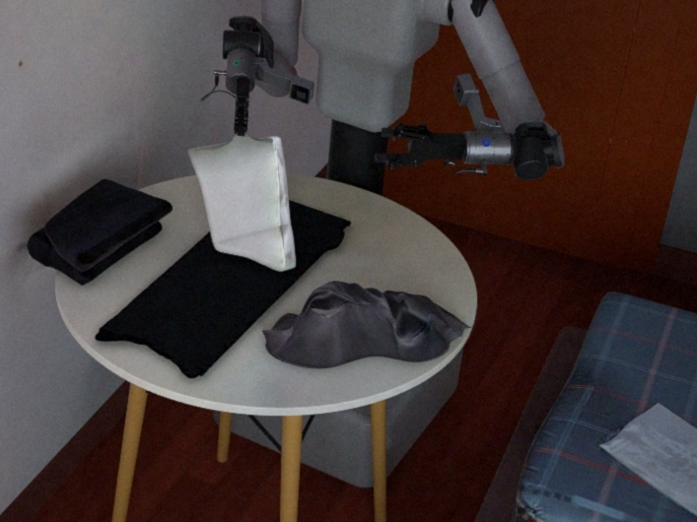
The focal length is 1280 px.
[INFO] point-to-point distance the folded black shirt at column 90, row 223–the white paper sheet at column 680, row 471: 120 centimeters
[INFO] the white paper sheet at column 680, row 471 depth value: 238 centimeters
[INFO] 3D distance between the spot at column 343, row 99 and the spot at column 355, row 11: 21 centimeters
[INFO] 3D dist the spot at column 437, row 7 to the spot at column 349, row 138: 38 centimeters
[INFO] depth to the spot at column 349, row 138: 277 centimeters
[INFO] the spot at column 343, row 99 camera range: 271 centimeters
